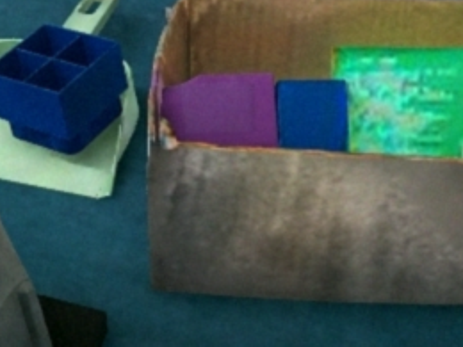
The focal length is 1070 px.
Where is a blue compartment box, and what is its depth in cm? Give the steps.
Position in the image: (64, 77)
Endpoints: (10, 129), (113, 41)
Size in the image = sqrt((113 - 10)^2 + (129 - 41)^2) = 135 px
Physical size: about 9.0 cm
Depth = focal length * physical size / size in the image = 1070 * 9.0 / 135 = 71.3 cm
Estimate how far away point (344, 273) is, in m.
0.611
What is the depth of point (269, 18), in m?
0.675
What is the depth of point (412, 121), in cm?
61.5
